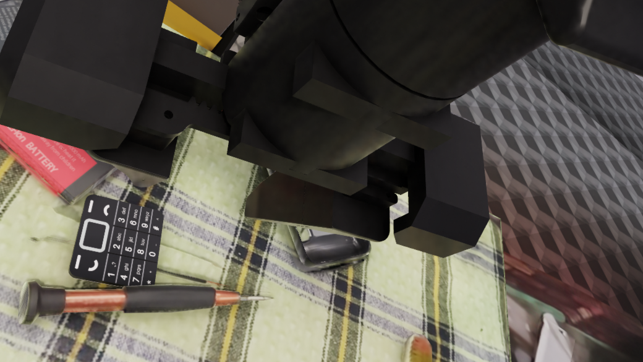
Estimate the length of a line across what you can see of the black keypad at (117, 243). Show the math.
Physical size ≈ 4.2 cm
Opposite edges: (76, 234), (158, 253)
Apparent size = √((158 - 76)² + (253 - 234)²) = 84 px
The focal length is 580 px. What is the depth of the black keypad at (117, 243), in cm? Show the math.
Distance from the camera = focal length · physical size / apparent size = 580 · 4.2 / 84 = 29.0 cm
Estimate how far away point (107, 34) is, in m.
0.173
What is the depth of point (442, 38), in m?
0.134
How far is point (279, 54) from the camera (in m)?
0.168
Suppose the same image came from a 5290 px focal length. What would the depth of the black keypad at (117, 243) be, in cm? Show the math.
Distance from the camera = focal length · physical size / apparent size = 5290 · 4.2 / 84 = 264.5 cm
